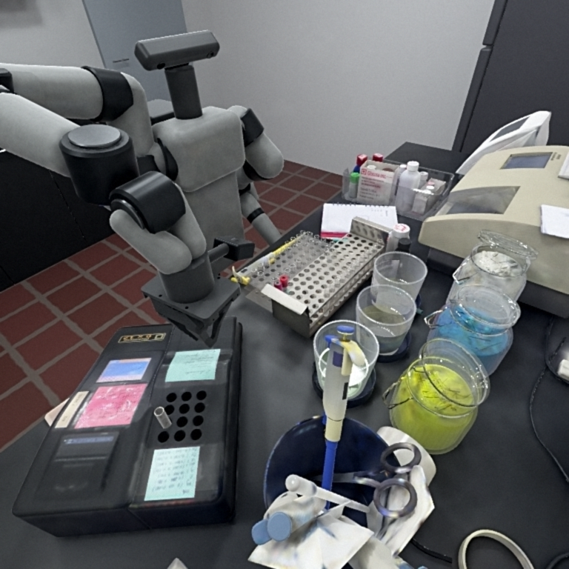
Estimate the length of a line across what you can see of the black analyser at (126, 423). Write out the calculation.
True size ≈ 33.1 cm
Opposite edges: (119, 328), (136, 531)
Apparent size = √((136 - 119)² + (531 - 328)²) = 204 px
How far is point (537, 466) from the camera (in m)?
0.480
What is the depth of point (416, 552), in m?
0.414
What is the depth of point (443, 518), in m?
0.439
